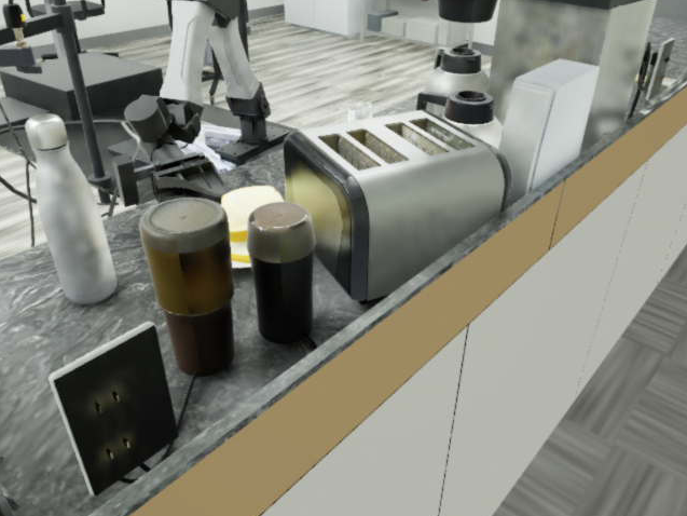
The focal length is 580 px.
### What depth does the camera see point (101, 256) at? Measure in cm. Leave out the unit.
80.5

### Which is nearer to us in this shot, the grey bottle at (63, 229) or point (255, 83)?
grey bottle at (63, 229)

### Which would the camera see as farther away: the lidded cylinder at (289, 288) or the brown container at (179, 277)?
lidded cylinder

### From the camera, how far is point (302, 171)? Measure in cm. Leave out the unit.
86.3

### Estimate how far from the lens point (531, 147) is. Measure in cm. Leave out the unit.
87.8

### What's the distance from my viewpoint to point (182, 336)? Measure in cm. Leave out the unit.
67.5

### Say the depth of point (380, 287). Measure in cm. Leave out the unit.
81.9

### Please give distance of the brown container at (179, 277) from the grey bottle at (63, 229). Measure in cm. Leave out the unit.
23.8

